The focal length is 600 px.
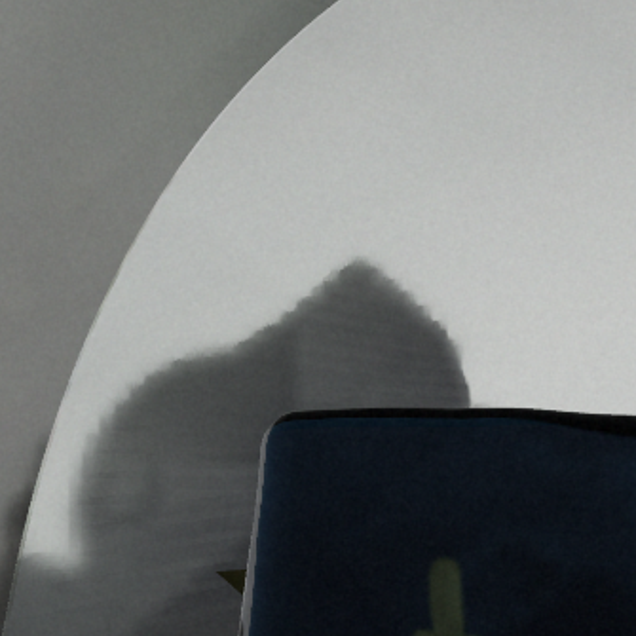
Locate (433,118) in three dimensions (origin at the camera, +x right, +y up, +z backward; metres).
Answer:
(0.082, 0.139, -0.388)

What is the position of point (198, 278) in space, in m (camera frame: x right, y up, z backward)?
(-0.065, 0.030, -0.388)

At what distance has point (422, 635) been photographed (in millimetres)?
107

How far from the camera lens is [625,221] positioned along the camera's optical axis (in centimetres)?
33.0

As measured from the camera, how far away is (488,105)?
381 mm

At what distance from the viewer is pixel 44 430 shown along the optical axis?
712mm

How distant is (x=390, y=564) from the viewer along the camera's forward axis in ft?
0.363

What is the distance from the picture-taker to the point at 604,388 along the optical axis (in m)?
0.305

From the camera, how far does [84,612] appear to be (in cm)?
33.9

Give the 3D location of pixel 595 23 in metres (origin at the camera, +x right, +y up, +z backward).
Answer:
(0.206, 0.218, -0.384)

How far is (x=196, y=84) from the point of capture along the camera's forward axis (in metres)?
0.648

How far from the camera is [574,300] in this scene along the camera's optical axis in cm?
32.3
